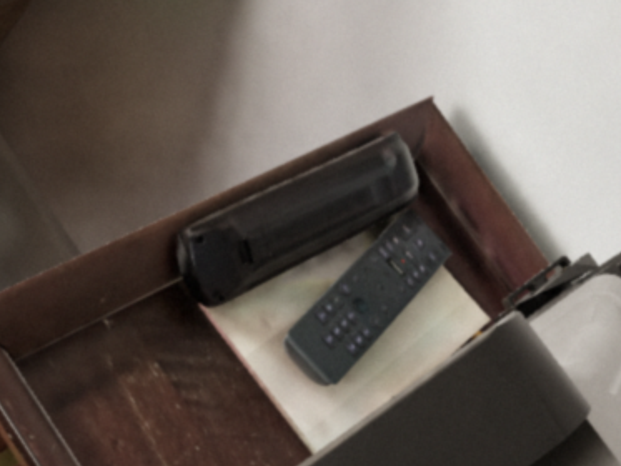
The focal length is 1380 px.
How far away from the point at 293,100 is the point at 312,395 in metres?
0.37

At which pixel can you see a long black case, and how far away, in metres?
(227, 272), 0.792 metres

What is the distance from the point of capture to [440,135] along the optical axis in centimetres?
97.4

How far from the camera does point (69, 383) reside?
2.412ft

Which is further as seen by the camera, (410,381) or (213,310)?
(410,381)

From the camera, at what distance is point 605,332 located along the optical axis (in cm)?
42.7

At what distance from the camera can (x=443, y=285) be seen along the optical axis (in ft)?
3.04

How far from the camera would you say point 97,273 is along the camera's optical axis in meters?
0.75

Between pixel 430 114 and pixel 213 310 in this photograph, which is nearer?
pixel 213 310

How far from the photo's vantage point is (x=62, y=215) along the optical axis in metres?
1.38

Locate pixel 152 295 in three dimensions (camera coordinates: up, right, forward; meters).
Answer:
(-0.036, -0.091, 0.795)

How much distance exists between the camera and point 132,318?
779 mm

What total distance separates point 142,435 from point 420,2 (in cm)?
42.1

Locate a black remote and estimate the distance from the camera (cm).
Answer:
[325,360], 79.9 cm

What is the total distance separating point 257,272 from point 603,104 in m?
0.29

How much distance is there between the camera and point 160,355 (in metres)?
0.78

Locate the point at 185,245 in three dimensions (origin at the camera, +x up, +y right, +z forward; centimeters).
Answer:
(-0.7, -7.2, 79.2)

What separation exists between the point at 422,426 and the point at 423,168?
67.4cm
